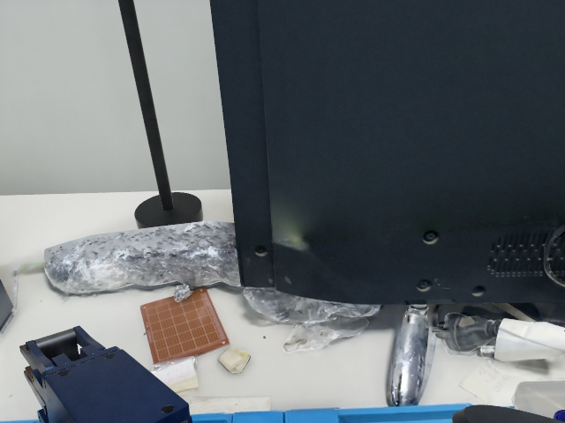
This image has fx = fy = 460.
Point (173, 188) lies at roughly 736 millimetres from the camera.
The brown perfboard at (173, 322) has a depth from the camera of 469 millimetres.
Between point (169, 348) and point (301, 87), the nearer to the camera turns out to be point (301, 87).
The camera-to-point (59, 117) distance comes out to 676 millimetres.
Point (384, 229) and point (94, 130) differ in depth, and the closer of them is point (384, 229).
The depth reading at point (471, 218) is 365 millimetres.
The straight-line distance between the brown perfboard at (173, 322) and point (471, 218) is 300 millimetres.
